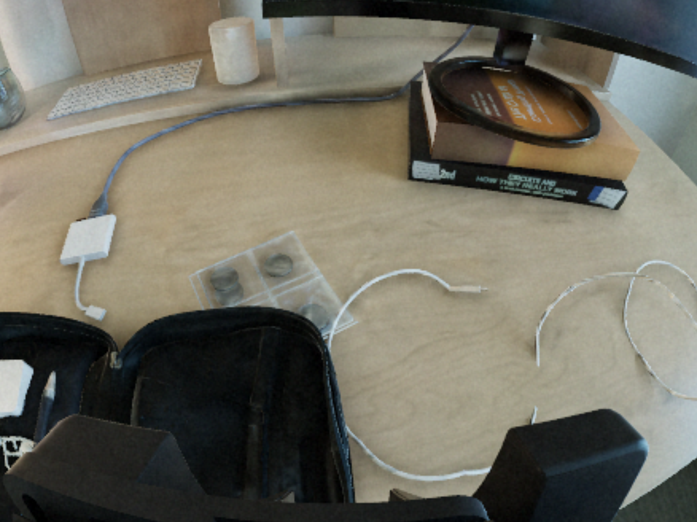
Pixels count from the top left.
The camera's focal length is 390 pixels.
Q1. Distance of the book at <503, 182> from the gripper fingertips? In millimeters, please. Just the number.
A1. 338

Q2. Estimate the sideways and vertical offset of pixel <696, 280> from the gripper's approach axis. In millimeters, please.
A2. right 389 / up 21

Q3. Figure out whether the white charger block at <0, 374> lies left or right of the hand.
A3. left

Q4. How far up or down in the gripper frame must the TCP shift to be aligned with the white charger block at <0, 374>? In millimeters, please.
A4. down 17

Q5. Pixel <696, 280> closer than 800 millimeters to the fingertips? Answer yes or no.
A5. yes

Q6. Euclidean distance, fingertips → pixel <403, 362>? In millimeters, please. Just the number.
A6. 140

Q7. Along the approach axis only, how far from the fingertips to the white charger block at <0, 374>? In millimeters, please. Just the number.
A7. 72

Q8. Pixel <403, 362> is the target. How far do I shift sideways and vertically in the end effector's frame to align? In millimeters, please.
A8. right 45 / down 11

